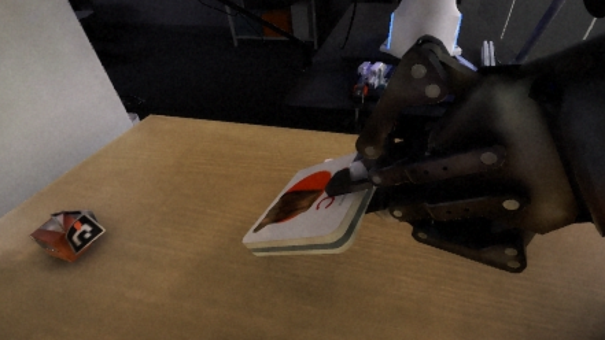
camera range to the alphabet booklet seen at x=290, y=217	19.8 cm
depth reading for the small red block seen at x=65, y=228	27.7 cm
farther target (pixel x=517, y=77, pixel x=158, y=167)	Pixel x=158, y=167
